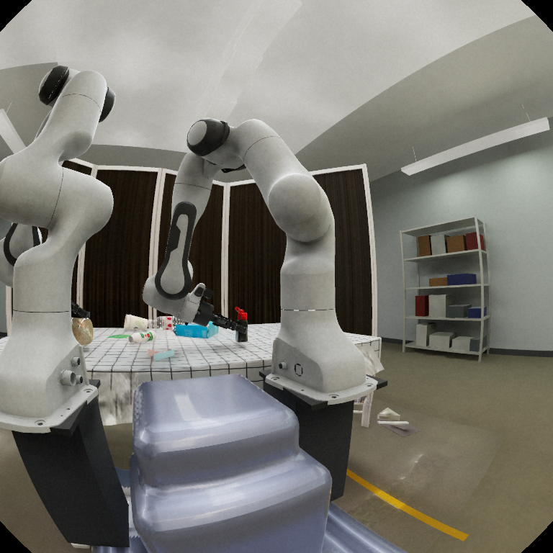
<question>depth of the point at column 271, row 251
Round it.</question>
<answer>173cm</answer>
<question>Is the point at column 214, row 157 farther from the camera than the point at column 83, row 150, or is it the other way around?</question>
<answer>the point at column 214, row 157</answer>
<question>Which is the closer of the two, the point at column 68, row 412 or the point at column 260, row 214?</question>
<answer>the point at column 68, row 412</answer>
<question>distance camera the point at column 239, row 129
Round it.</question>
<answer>54cm</answer>
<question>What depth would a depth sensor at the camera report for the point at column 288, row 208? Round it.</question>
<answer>40cm</answer>
